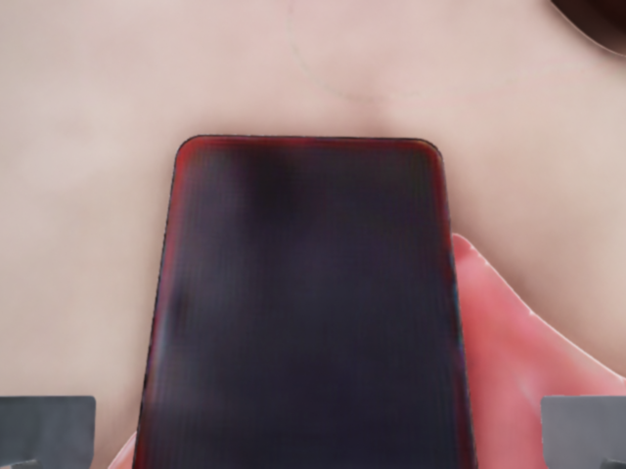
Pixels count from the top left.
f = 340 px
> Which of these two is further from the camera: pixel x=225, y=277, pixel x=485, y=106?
pixel x=485, y=106
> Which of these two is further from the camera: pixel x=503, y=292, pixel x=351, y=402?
pixel x=503, y=292
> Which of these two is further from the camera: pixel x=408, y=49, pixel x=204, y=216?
pixel x=408, y=49
